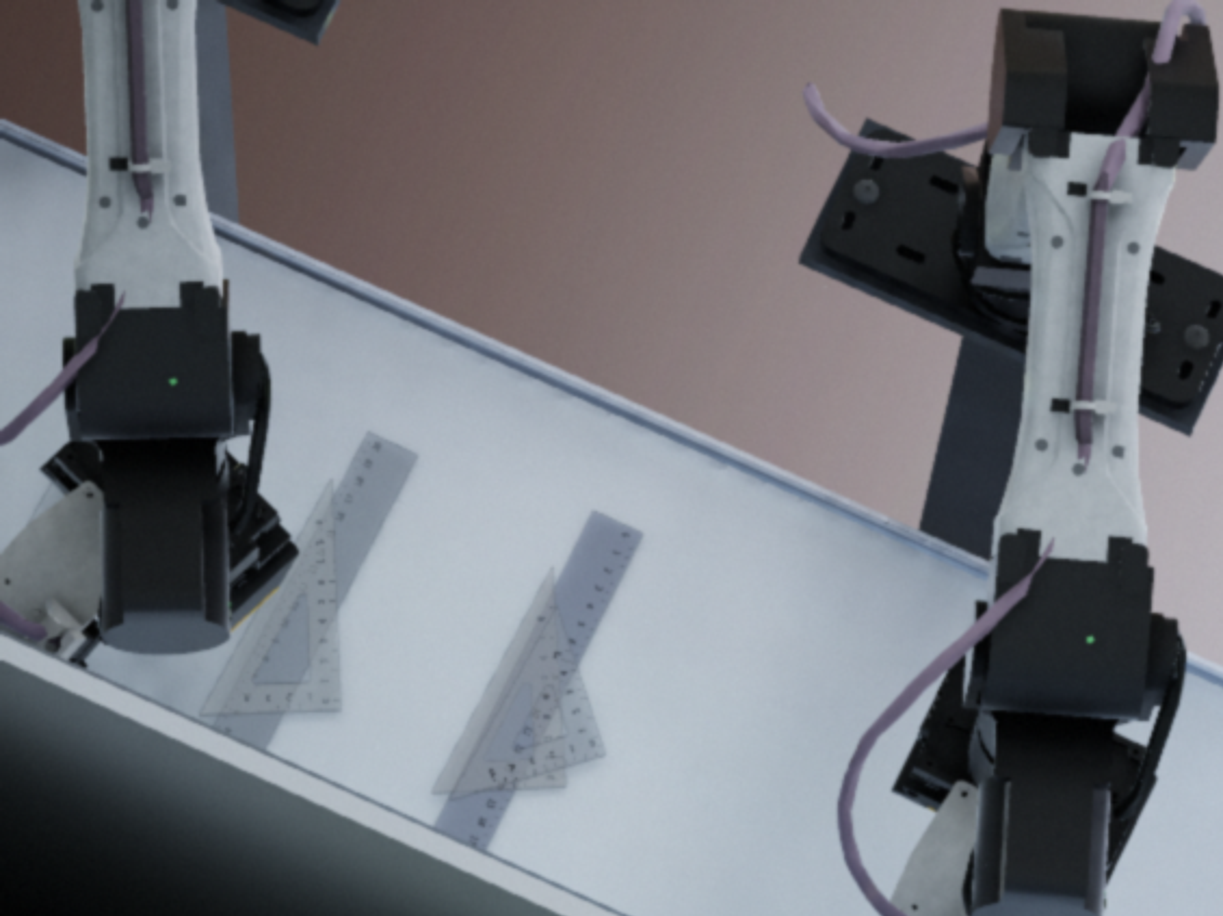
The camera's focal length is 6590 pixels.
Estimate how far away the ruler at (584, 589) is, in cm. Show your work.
Actual span ≈ 6.0 cm
Opposite edges: (565, 628), (618, 522)
Apparent span = √((618 - 565)² + (628 - 522)²) = 119 px
Depth = focal length × actual span / apparent span = 6590 × 6.0 / 119 = 332.3 cm
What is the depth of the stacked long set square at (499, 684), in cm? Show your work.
Actual span ≈ 11.8 cm
Opposite edges: (441, 794), (553, 585)
Apparent span = √((553 - 441)² + (794 - 585)²) = 237 px
Depth = focal length × actual span / apparent span = 6590 × 11.8 / 237 = 328.1 cm
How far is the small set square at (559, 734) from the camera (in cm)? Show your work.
Actual span ≈ 5.4 cm
Opposite edges: (502, 703), (600, 757)
Apparent span = √((600 - 502)² + (757 - 703)²) = 112 px
Depth = focal length × actual span / apparent span = 6590 × 5.4 / 112 = 317.7 cm
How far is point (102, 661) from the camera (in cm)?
315.0
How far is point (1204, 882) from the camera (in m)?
3.150
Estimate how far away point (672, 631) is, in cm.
317.2
